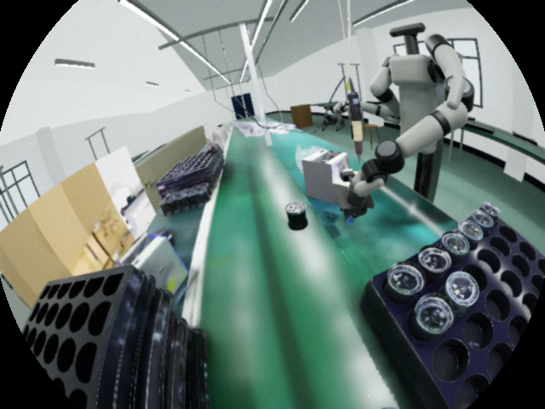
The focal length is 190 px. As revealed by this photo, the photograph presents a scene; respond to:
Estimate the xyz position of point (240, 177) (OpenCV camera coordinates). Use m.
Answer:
(-0.197, -0.165, 1.180)

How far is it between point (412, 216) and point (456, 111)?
398 mm

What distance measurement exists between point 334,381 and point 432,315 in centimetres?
20.9

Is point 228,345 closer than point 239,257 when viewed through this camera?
Yes

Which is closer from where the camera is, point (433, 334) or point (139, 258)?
point (433, 334)

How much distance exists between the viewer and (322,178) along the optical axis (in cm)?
71.4

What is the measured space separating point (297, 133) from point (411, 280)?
1.978m

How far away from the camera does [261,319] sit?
392 millimetres

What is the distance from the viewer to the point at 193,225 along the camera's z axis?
2.623 ft

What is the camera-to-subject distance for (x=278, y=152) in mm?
1470

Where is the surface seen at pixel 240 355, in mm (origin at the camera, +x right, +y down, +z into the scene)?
(-67, 318, 319)

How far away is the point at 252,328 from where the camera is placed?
376 millimetres

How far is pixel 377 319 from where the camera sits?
266 mm

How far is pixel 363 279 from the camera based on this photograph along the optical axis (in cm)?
42.1

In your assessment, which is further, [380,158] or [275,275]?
[275,275]

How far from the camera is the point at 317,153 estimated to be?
77.5 centimetres

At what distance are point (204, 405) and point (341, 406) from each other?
0.815 ft

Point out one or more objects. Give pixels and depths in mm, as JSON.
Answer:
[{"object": "dark housing", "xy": [469, 226], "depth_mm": 282}, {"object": "stacked trays", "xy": [197, 163], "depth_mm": 1198}, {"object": "black cylinder", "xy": [434, 258], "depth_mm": 259}]
